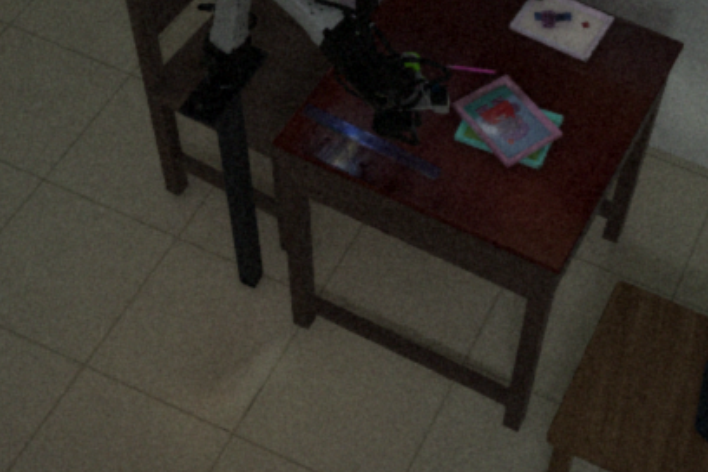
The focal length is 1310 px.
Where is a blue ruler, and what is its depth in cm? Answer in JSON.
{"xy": [354, 132], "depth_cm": 259.8}
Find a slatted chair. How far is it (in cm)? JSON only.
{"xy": [644, 379], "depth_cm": 269.7}
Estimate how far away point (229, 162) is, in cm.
283.5
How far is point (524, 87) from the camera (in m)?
2.707
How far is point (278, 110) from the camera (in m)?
3.048
